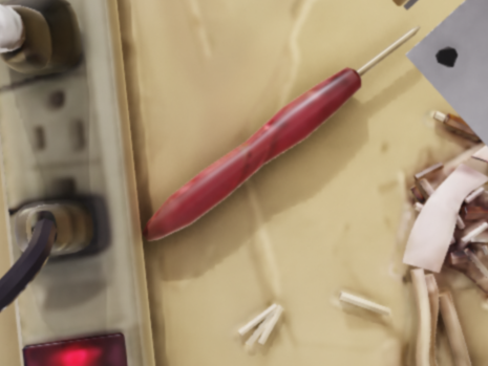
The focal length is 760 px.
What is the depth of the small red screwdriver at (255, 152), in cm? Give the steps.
True size ~ 14.2 cm
Opposite edges: (146, 238), (417, 26)
Size in pixels = sqrt((417 - 146)**2 + (238 - 26)**2) = 344 px
Distance = focal length * true size / size in pixels = 760 * 14.2 / 344 = 31.4 cm
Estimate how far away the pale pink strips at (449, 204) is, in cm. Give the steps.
True size ~ 4.8 cm
Opposite edges: (416, 266), (470, 167)
Size in pixels = sqrt((470 - 416)**2 + (266 - 167)**2) = 113 px
Distance = focal length * true size / size in pixels = 760 * 4.8 / 113 = 32.3 cm
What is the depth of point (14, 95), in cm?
26.6
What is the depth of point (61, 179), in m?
0.268
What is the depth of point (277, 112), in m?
0.308
